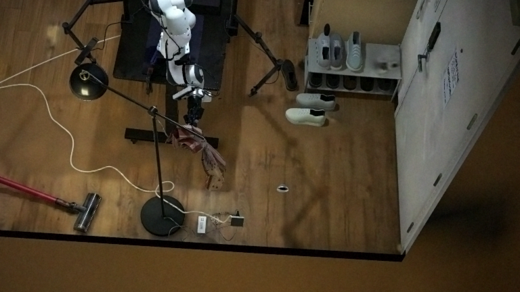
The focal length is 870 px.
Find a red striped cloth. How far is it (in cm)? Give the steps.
Pixel: (213, 169)
Edges: (211, 146), (217, 191)
Size in the image = sqrt((217 - 211)**2 + (191 - 146)**2) = 45 px
True size ~ 25.0 cm
Distance = focal length * true size / size in the image = 870 * 25.0 / 45 = 483.3 cm
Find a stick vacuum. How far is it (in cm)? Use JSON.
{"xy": [93, 201], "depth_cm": 539.4}
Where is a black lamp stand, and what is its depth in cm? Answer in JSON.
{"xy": [93, 84], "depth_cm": 452.7}
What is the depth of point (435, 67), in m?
4.927
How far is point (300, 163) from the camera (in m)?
5.703
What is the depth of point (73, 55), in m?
5.965
